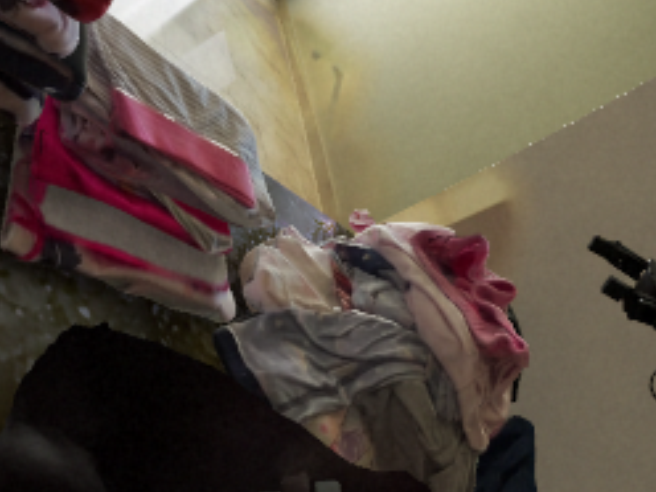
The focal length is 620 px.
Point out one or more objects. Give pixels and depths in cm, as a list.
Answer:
- grey shorts (281,347): 58.0 cm
- folded magenta garment (162,207): 46.1 cm

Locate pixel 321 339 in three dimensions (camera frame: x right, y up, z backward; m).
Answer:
(-0.006, -0.093, -0.613)

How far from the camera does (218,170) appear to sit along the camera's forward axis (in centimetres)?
48.2

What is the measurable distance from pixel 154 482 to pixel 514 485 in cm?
57.5

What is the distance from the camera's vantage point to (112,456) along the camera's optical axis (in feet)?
0.798

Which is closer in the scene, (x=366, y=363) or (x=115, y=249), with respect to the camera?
(x=115, y=249)

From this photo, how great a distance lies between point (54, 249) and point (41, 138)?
76 mm

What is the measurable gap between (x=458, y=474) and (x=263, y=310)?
0.272 metres

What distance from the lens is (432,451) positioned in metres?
0.585

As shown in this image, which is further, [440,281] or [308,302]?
[440,281]

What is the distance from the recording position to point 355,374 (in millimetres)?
602

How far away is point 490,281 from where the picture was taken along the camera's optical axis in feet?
2.338

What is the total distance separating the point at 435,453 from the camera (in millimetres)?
588

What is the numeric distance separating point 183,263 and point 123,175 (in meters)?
0.093

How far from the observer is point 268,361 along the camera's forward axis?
55.4 centimetres

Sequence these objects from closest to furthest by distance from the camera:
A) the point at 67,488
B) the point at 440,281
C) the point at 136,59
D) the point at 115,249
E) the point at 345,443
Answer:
the point at 67,488 < the point at 115,249 < the point at 136,59 < the point at 345,443 < the point at 440,281

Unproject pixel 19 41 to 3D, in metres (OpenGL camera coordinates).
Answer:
(-0.153, 0.101, -0.270)

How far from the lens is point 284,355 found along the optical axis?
571 mm
